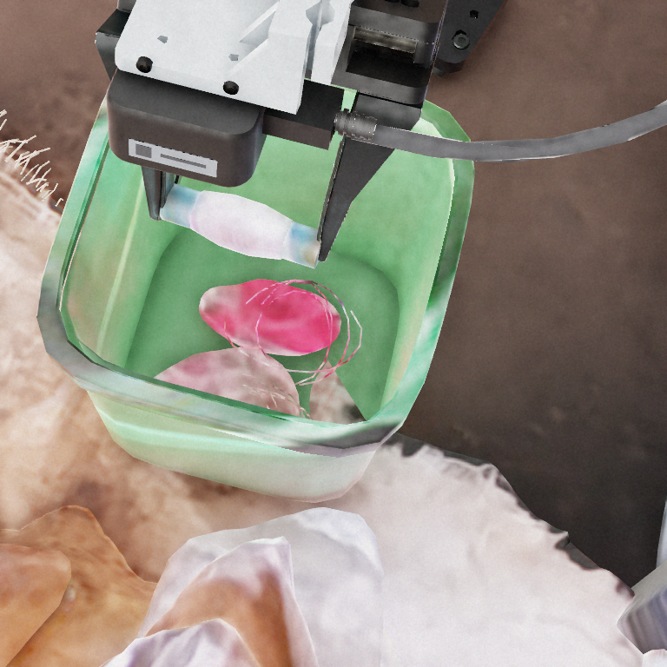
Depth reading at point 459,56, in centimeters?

79.1 centimetres.

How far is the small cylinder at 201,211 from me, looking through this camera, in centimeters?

50.4 centimetres.

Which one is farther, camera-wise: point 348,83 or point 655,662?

Point 655,662.

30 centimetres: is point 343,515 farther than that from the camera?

Yes.

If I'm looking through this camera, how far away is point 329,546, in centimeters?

61.6 centimetres.

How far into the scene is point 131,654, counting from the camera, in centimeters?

48.5 centimetres.

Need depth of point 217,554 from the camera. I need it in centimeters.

61.2 centimetres.

